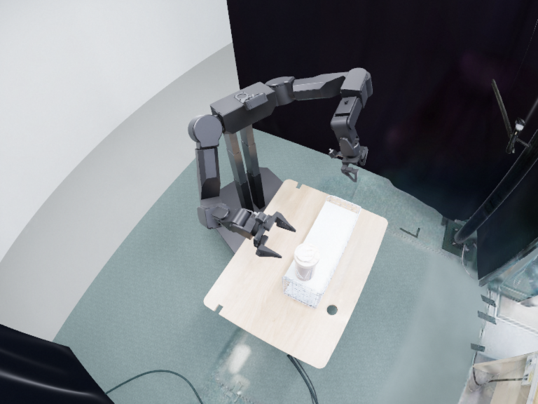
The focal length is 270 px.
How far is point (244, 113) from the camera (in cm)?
105.7
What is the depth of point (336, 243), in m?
1.019
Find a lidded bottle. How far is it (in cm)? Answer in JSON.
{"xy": [305, 258], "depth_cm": 80.5}
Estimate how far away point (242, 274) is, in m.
1.189
